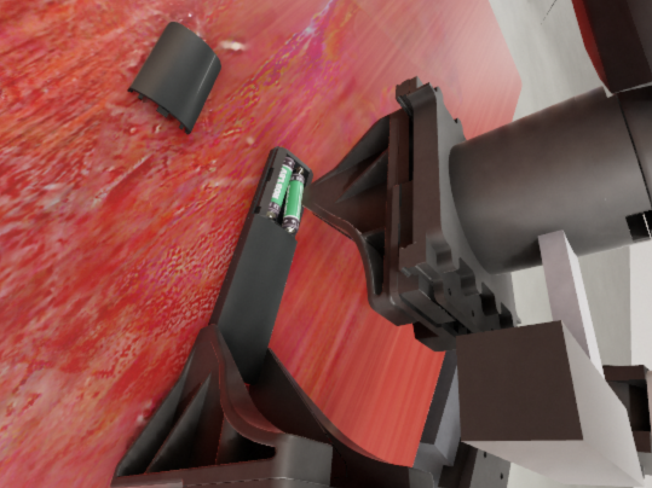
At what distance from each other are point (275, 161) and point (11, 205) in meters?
0.14

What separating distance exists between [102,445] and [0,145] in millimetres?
134

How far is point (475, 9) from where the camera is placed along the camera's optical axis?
63.7cm

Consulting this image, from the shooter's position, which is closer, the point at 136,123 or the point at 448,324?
the point at 448,324

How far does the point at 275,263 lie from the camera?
0.26 m

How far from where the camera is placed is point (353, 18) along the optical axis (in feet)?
1.29

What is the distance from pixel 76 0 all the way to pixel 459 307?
230 millimetres

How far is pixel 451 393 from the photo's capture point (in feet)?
1.34

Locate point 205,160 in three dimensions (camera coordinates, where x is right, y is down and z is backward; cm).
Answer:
(-7.0, -4.9, -25.3)

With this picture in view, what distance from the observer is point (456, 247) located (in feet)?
0.48

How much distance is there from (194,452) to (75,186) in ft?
0.42

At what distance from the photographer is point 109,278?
20.4 centimetres

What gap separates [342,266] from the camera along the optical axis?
1.062 ft

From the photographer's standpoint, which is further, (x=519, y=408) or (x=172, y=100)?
(x=172, y=100)

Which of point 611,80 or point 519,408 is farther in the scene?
point 611,80

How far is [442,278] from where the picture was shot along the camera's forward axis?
14.3 cm

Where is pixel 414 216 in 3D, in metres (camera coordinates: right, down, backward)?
(0.031, -0.009, -0.149)
